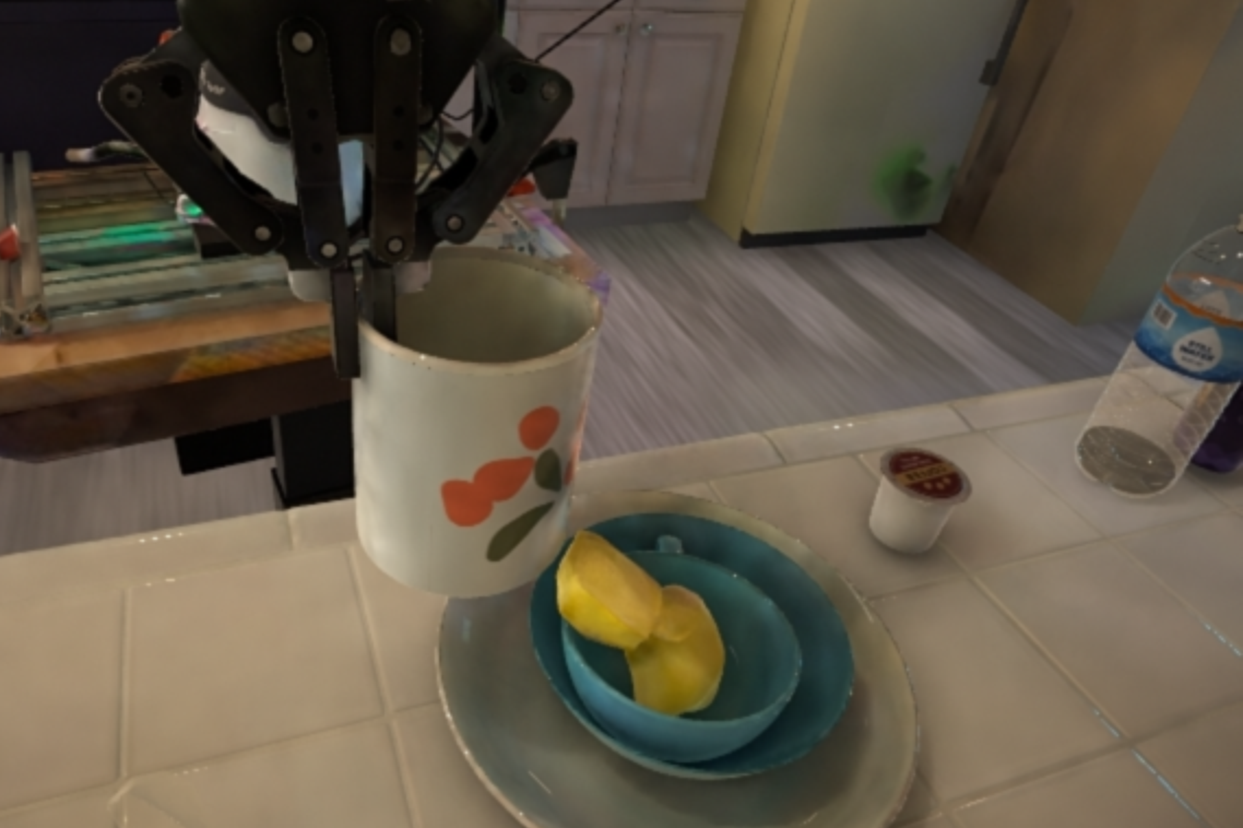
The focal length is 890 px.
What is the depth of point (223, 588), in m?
0.456
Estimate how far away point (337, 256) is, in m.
0.262
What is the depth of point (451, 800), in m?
0.375
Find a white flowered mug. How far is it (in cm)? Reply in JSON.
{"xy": [470, 510], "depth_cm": 29.2}
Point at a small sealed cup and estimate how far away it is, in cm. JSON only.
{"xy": [929, 488], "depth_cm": 50.0}
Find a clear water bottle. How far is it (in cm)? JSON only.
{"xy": [1185, 385], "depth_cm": 53.0}
